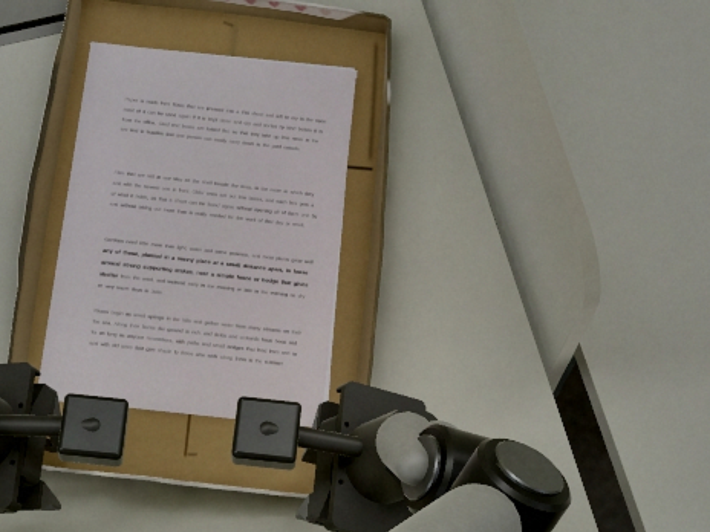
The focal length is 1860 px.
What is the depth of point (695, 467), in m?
1.397
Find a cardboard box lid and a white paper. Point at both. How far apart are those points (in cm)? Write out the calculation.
Cardboard box lid: at (147, 22), depth ≈ 147.8 cm
White paper: at (143, 306), depth ≈ 139.6 cm
Offset across the image ≈ 22.8 cm
Depth offset = 147.8 - 139.6 = 8.2 cm
Straight-line distance = √(offset across the image² + depth offset²) = √(22.8² + 8.2²) = 24.2 cm
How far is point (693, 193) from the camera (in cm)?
147.3
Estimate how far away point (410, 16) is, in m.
1.508
